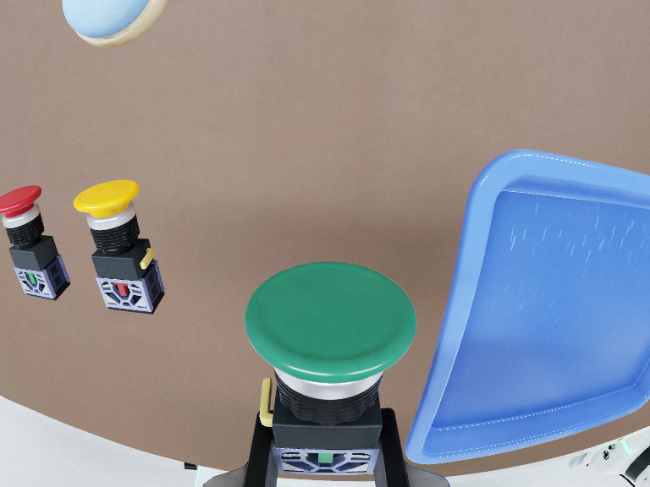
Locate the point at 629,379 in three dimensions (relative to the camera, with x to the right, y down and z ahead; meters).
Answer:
(0.350, 0.156, 0.255)

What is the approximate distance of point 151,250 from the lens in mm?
180

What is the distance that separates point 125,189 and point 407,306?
15.7cm

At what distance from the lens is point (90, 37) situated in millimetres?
126

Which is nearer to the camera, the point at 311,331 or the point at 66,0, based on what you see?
the point at 311,331

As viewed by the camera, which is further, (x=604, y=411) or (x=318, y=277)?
(x=604, y=411)

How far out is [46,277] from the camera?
175 mm

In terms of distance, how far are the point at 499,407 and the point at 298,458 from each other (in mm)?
238

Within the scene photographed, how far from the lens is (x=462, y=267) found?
16.8cm

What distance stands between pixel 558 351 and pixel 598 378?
10.0 centimetres

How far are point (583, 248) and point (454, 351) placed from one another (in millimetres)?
120

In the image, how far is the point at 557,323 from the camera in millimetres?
214

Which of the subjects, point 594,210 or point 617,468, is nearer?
point 594,210

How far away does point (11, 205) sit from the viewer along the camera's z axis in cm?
14.3

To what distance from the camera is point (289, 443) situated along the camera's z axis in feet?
0.292

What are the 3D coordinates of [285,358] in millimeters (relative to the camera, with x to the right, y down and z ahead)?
(-8, 22, 62)

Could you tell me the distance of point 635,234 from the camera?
18.5cm
